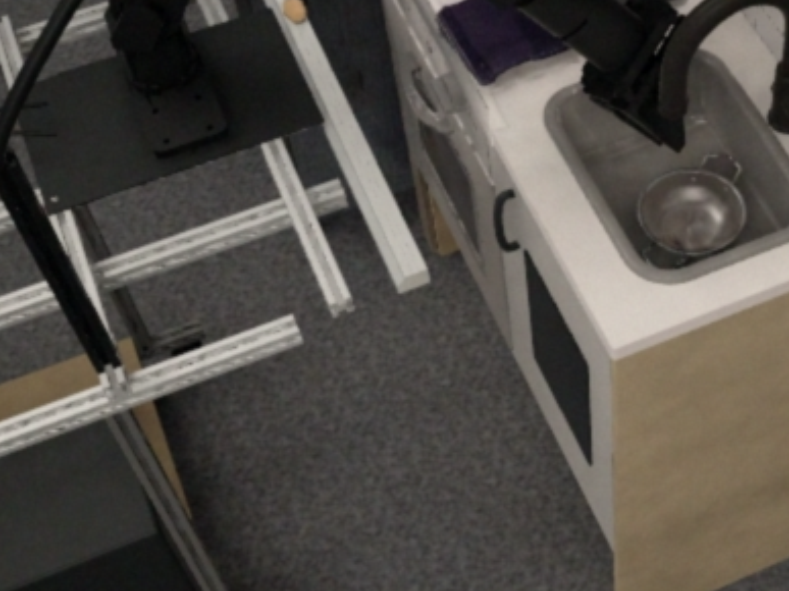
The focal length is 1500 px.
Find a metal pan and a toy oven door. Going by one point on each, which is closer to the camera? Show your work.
Metal pan: at (679, 200), depth ≈ 139.5 cm
Toy oven door: at (457, 188), depth ≈ 169.5 cm
Depths: 139.5 < 169.5
Closer to the camera: metal pan
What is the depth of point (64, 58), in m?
2.310
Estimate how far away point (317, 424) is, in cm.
193.2
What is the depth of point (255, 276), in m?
2.068
